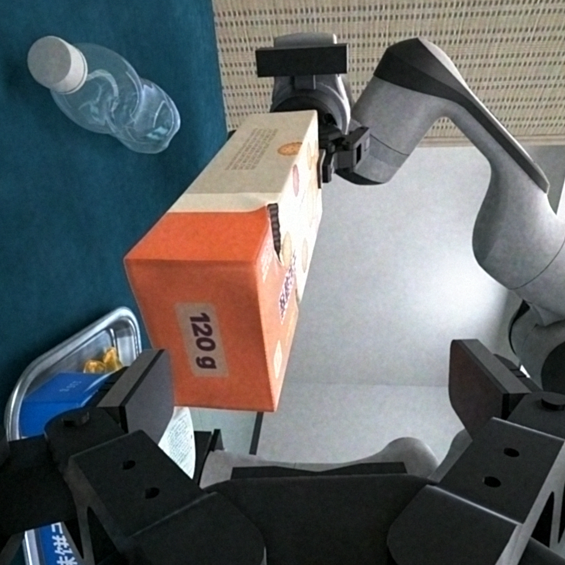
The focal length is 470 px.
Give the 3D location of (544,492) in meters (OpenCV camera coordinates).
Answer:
(0.039, 0.031, 0.069)

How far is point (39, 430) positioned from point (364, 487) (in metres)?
0.30

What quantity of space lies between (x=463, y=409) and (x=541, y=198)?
1.684 feet

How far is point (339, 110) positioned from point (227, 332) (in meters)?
0.37

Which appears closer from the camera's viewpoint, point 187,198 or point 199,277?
point 199,277

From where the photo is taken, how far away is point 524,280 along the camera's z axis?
0.58 m

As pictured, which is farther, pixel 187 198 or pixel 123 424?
pixel 187 198

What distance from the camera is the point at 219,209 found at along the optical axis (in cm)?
22.3

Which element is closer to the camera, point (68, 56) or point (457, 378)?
point (457, 378)

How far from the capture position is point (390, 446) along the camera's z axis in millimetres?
812

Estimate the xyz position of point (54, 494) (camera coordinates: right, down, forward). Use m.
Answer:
(-0.046, 0.043, 0.098)

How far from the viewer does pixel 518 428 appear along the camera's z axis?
0.08 m

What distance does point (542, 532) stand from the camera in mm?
79

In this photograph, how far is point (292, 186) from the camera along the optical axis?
10.21 inches

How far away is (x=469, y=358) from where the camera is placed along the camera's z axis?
12.6 centimetres

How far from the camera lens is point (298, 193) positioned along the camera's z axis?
28.0cm

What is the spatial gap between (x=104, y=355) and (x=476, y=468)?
1.277 feet
